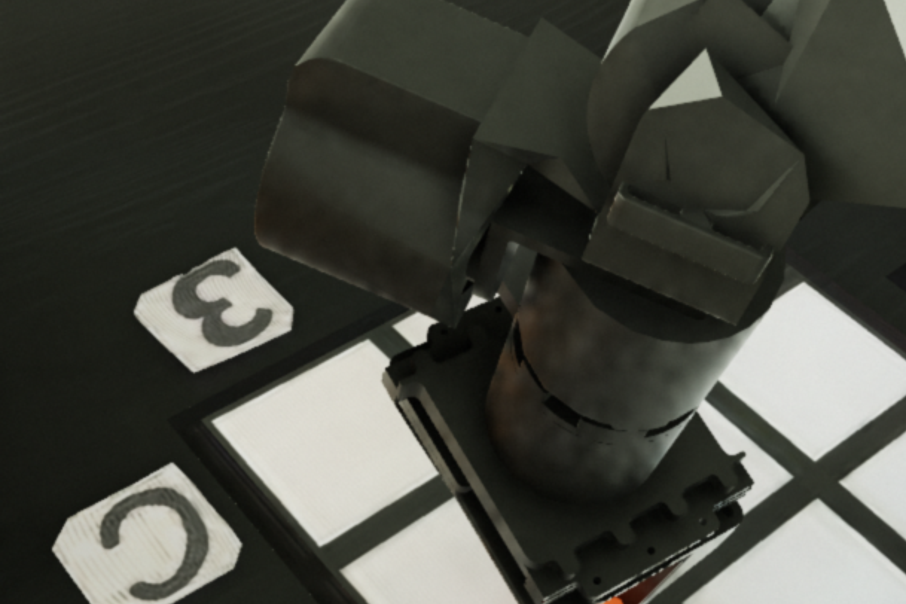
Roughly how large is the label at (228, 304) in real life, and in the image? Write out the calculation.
Actual size ≈ 5.9 cm
Edge pixels: (160, 340), (269, 284)
Size in pixels = √((269 − 160)² + (340 − 284)²) = 123 px
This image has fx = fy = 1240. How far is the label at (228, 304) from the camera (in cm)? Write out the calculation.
Distance = focal length × actual size ÷ size in pixels = 1240 × 5.9 ÷ 123 = 59.5 cm
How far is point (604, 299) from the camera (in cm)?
28.0
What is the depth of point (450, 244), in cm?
28.5
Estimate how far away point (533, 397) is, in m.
0.329
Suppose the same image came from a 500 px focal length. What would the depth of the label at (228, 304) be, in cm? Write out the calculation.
Distance = focal length × actual size ÷ size in pixels = 500 × 5.9 ÷ 123 = 24.0 cm
